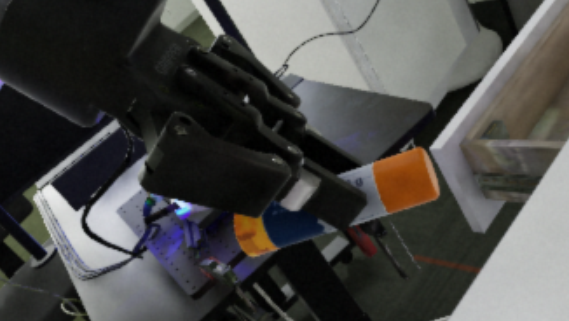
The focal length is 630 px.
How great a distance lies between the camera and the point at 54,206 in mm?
1529

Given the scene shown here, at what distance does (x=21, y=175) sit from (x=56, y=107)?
123.0cm

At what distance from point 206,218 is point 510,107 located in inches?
18.41

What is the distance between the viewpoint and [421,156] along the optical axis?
0.297 metres

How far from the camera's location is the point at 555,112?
91.9 centimetres

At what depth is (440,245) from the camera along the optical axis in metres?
1.899

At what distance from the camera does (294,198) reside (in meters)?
0.285

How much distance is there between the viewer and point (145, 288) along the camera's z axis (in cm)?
98.3

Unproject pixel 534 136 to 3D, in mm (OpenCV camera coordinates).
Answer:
(356, -33, 900)

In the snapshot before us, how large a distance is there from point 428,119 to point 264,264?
0.326 m

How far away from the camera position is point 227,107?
27.8 cm

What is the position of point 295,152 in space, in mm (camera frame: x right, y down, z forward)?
(5, -3, 286)

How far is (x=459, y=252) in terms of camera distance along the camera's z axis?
72.13 inches

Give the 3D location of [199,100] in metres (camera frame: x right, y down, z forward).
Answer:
(-0.037, -0.026, 0.279)

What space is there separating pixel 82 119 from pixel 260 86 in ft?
0.280

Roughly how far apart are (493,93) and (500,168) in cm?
11.9

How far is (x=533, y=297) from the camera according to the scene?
48.5 centimetres
